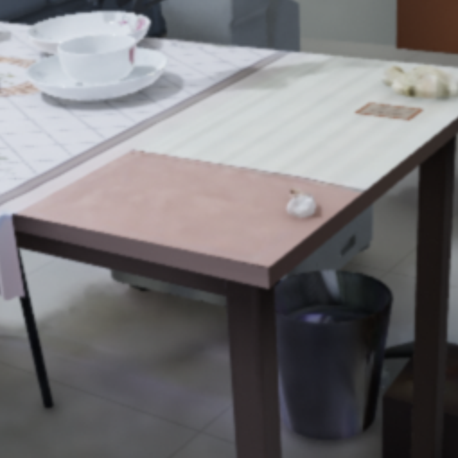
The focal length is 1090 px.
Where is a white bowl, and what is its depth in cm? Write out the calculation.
Location: (108, 58)
Opposite edges: (59, 60), (134, 60)
Span in pixels = 134 − 59 = 75 px
True span ≈ 10.8 cm
Distance = focal length × true span ÷ span in pixels = 1090 × 10.8 ÷ 75 = 157.0 cm
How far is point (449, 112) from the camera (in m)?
1.427
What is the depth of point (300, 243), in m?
1.107
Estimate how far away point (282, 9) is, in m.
2.515
